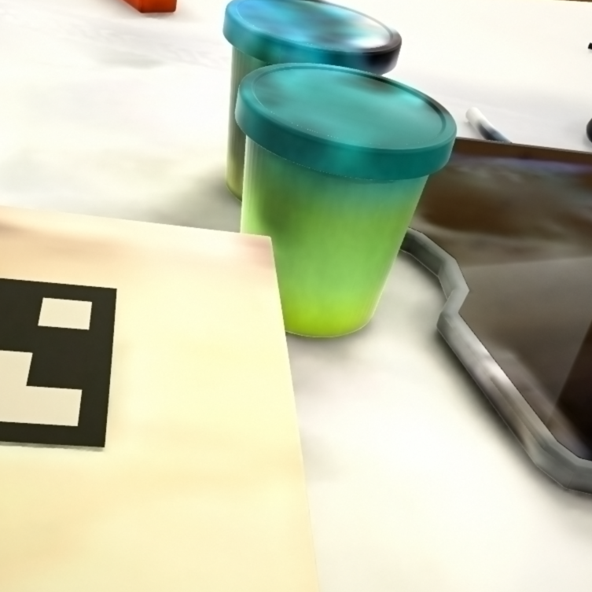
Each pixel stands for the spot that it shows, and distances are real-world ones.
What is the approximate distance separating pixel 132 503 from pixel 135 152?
11.13 inches

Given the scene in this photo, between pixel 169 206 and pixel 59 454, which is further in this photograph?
pixel 169 206

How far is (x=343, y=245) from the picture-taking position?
292mm

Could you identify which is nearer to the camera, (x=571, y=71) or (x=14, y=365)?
(x=14, y=365)

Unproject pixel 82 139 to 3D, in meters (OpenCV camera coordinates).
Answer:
(-0.098, -0.072, 0.418)

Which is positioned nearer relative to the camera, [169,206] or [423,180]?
[423,180]

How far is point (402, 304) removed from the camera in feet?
1.14

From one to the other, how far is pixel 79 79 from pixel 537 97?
292 millimetres

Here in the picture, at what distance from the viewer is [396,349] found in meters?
0.32

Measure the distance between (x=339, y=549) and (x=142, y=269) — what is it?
0.09 metres

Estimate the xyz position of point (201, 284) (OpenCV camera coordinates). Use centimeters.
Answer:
(-2.3, -0.3, 22.1)

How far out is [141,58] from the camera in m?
0.52

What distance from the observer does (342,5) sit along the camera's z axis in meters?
0.39

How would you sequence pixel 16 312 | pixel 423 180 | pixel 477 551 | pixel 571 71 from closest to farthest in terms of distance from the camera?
1. pixel 16 312
2. pixel 477 551
3. pixel 423 180
4. pixel 571 71

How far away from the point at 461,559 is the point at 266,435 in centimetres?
9.2

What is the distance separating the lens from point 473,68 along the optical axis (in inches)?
24.41

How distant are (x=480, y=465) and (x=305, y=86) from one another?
0.14 metres

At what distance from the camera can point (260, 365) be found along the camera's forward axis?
0.20 metres

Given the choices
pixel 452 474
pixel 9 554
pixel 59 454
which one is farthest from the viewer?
pixel 452 474

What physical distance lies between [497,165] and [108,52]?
0.23 m

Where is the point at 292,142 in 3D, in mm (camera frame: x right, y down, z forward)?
(-1, -45, 271)

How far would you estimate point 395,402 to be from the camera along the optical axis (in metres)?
0.29

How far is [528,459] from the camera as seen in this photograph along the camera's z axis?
283mm
